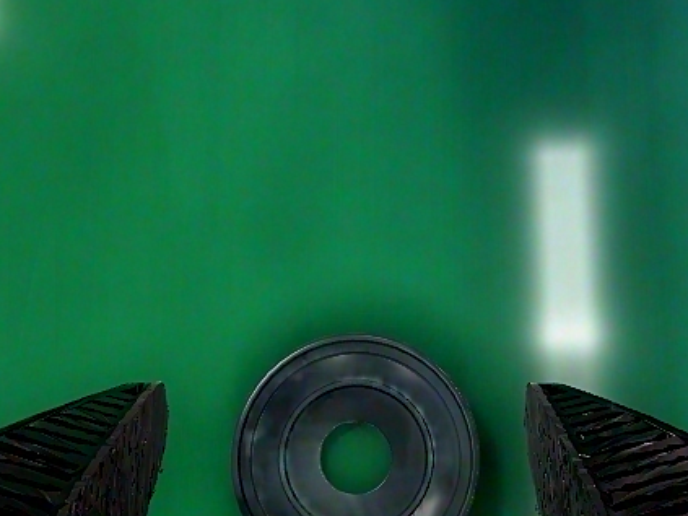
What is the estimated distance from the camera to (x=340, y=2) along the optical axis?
0.219 m

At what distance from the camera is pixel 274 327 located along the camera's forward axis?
0.673ft

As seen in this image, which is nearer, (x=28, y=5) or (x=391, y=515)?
(x=391, y=515)

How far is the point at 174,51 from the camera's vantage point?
218mm

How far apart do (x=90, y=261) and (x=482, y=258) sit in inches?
3.02

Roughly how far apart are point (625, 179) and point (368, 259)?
0.176 ft

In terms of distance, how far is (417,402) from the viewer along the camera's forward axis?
0.198 metres

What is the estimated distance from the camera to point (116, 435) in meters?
0.149

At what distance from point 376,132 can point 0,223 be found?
0.251 feet

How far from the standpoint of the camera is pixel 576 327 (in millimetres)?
203

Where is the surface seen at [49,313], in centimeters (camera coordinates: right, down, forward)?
(-5.7, 1.1, 20.7)

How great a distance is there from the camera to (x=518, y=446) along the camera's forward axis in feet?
0.653

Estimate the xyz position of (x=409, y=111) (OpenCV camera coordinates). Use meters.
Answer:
(0.013, -0.030, 0.214)

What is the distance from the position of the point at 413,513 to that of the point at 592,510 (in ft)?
0.226

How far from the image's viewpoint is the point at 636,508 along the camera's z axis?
12.8 centimetres

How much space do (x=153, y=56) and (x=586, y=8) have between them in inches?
3.54

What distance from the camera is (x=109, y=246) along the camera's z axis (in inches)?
8.26

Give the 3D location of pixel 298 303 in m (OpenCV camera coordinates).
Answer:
(-0.009, 0.009, 0.206)

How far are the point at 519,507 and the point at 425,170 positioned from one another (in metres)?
0.067
